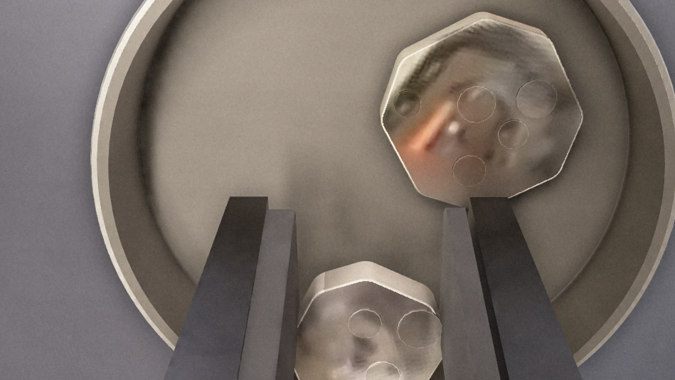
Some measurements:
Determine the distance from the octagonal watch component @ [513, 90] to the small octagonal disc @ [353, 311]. It's about 3.2 cm.
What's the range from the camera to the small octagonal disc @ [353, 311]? Estimated at 9.1 cm.
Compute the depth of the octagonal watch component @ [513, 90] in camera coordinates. Its depth is about 9.9 cm.
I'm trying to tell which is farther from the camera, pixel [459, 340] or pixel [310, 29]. I'd go with pixel [310, 29].
